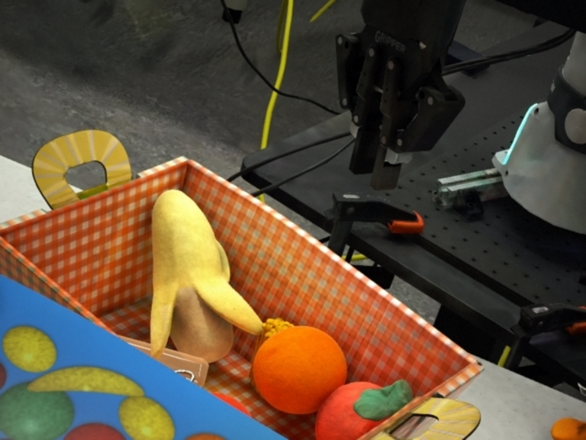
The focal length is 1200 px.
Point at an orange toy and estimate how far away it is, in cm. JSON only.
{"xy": [291, 376], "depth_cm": 74.6}
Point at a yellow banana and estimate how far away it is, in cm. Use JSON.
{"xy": [196, 299], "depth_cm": 78.6}
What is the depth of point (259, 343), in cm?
80.3
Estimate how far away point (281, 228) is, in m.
0.816
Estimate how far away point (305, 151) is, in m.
1.383
